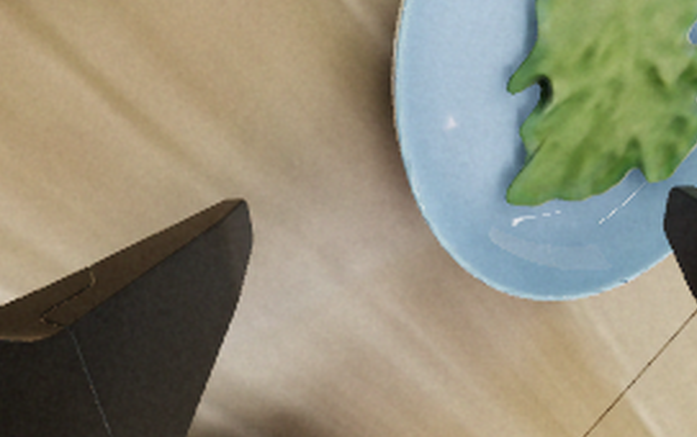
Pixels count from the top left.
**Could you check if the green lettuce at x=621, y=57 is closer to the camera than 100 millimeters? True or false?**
false

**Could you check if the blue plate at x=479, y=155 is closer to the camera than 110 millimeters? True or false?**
false

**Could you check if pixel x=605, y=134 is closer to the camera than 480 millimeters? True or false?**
true

